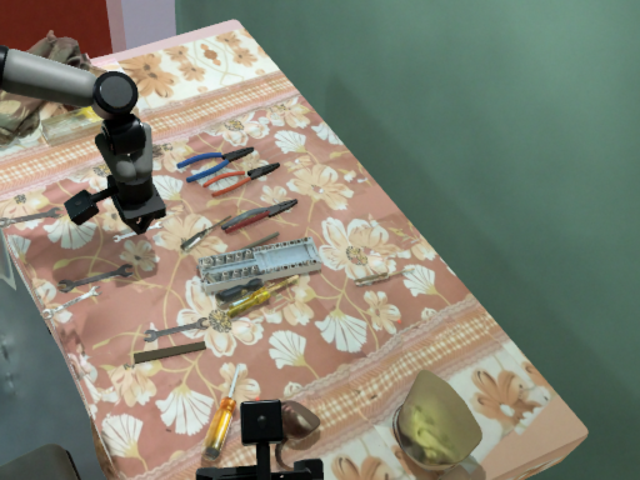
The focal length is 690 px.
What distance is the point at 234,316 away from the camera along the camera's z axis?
1131 millimetres

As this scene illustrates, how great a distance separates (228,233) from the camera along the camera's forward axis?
124.0cm

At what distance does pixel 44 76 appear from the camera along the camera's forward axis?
962mm

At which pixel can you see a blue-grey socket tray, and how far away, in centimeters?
(288, 255), 121.9 centimeters

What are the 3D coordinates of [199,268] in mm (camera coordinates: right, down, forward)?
(-205, 48, 1172)

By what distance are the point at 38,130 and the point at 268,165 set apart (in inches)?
17.58

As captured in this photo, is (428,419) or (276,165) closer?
(428,419)

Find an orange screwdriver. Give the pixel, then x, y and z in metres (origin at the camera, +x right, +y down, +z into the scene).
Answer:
[218, 430], at (-0.146, 0.273, 0.988)

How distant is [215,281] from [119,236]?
0.183m

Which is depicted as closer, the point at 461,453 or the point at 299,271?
the point at 461,453

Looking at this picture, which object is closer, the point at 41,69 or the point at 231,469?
the point at 231,469

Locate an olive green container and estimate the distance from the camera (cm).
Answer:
[425, 418], 99.9 cm

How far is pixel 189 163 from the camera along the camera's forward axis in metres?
1.332

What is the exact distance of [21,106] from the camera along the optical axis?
130.7 centimetres

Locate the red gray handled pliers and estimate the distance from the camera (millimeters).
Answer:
(281,206), 1291 millimeters

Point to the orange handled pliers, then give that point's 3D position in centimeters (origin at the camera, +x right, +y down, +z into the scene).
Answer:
(254, 171), at (-12.7, -13.2, 133.8)

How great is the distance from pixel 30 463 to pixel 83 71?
100.6cm

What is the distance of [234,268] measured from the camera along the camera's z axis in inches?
46.55

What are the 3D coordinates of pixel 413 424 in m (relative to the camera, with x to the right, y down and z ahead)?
(0.136, 0.270, 1.011)

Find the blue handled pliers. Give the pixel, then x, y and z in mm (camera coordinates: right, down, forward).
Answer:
(226,156), at (-183, -163, 1354)

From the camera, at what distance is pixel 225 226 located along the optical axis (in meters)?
1.244

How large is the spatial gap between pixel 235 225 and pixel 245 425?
60.0 cm

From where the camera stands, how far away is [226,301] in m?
1.141
